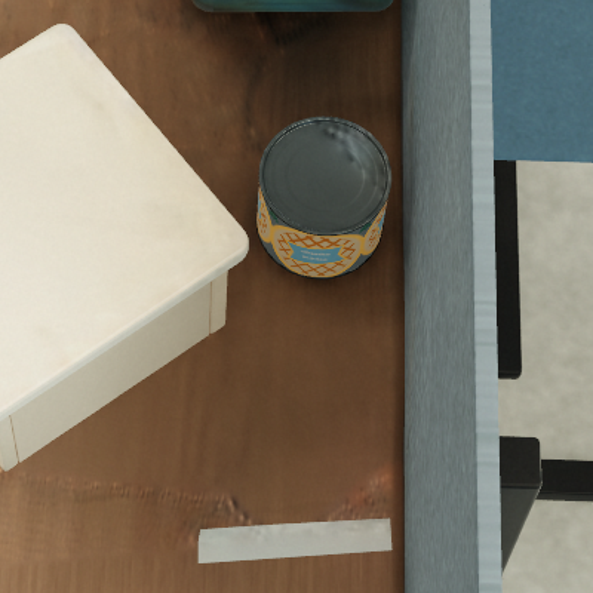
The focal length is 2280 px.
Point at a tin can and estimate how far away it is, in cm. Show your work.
Pixel: (343, 227)
Edge pixels: (320, 279), (327, 117)
Span in the image = √((327 - 320)² + (279 - 117)²) = 162 px
Real span ≈ 8.2 cm
Depth = focal length · real span / span in the image = 2280 · 8.2 / 162 = 115.4 cm
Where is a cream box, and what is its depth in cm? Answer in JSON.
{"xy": [65, 191], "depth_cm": 105.2}
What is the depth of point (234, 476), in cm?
110.3
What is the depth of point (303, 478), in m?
1.102
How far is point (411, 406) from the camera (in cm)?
108.4
